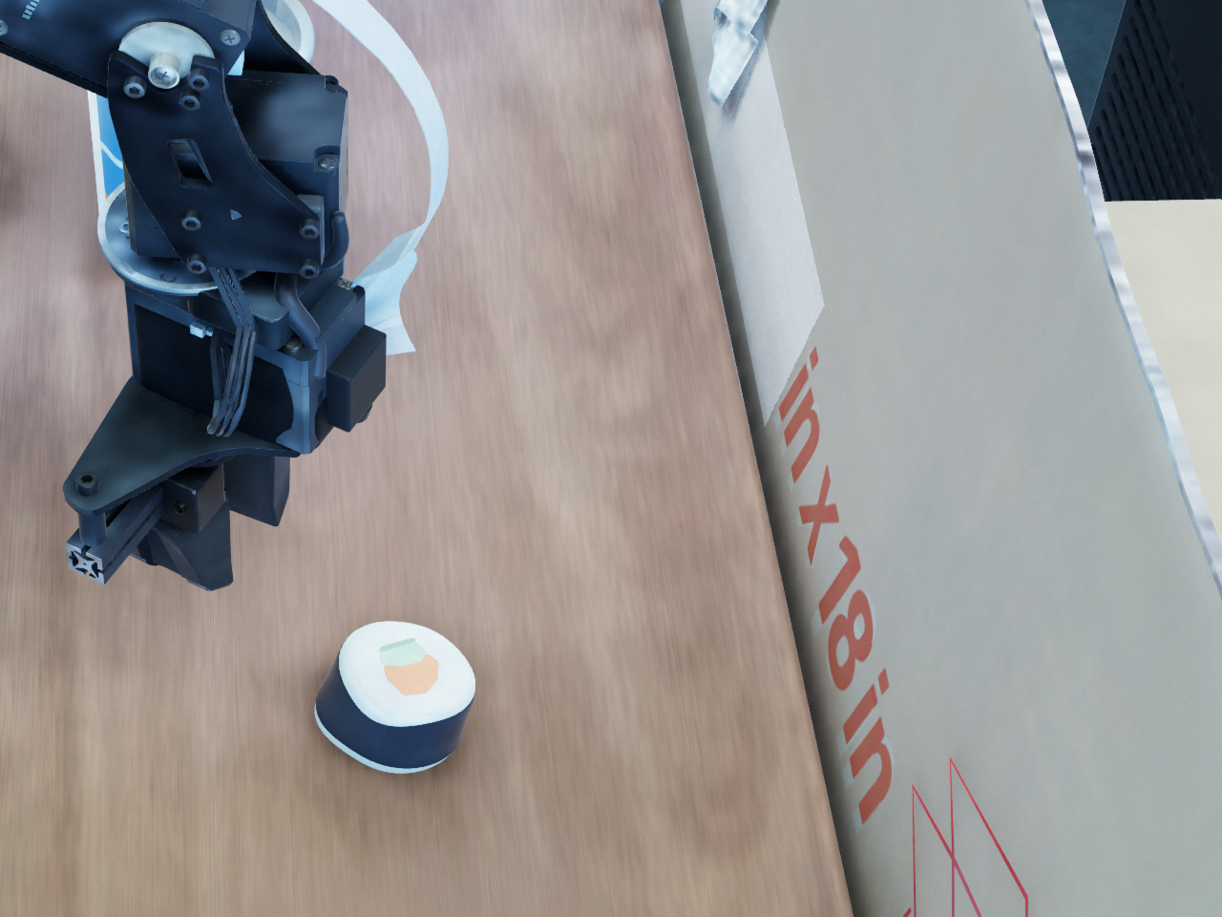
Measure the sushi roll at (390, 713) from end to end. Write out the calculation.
Actual size ≈ 4.0 cm
Opposite edges: (365, 764), (432, 630)
Size in pixels = sqrt((432 - 365)^2 + (764 - 630)^2) = 150 px
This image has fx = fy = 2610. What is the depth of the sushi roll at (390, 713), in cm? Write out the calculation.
Depth = focal length * actual size / size in pixels = 2610 * 4.0 / 150 = 69.6 cm
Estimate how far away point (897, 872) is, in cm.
67.2
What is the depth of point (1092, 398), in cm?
60.6
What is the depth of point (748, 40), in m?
0.844
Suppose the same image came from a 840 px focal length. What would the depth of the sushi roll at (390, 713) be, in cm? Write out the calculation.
Depth = focal length * actual size / size in pixels = 840 * 4.0 / 150 = 22.4 cm
